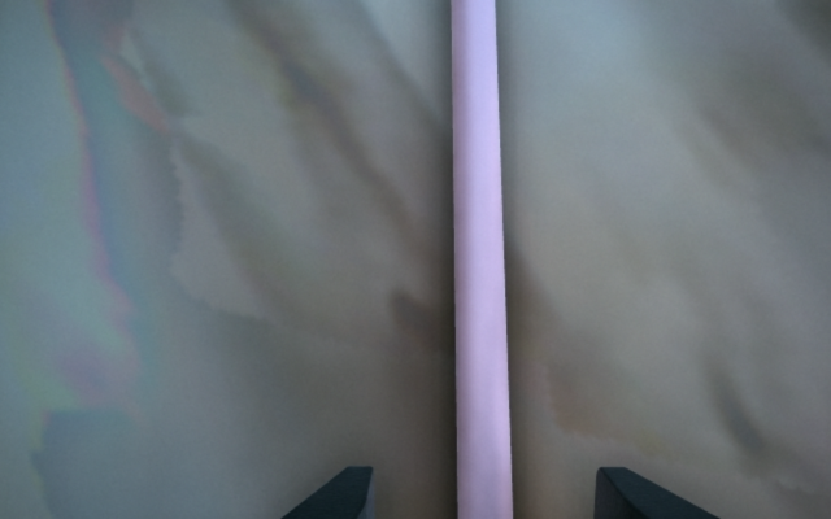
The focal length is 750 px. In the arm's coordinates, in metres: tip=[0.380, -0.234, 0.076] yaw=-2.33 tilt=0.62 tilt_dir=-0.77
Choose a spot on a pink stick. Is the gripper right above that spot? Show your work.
Pink stick: at (474, 297)
Where the gripper would land: (480, 508)
Gap right in the image: about 0.000 m
Gap up in the image: about 0.033 m
Image right, in the arm's axes = (cos(yaw), sin(yaw)) = (cos(-2.33), sin(-2.33)) = (-0.688, -0.725)
Image up, in the arm's axes = (-sin(yaw), cos(yaw)) = (0.725, -0.688)
Move = gap right * image right + gap up * image up = 0.000 * (-0.688, -0.725) + 0.033 * (0.725, -0.688) = (0.024, -0.023) m
New position = tip + move = (0.380, -0.234) + (0.024, -0.023) = (0.404, -0.257) m
Length of the move = sqrt(0.024^2 + (-0.023)^2) = 0.033 m
Lined up (within 0.02 m)? 0.033 >= 0.02, so no
